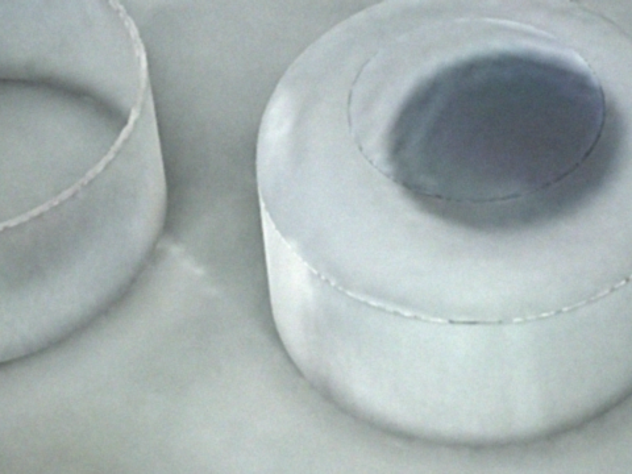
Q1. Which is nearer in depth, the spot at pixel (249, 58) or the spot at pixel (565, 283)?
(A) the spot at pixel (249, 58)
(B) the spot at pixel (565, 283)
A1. B

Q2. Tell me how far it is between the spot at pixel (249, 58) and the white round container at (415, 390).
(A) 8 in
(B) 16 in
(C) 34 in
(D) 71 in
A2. A

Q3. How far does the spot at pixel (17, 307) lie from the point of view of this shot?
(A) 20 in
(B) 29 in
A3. B

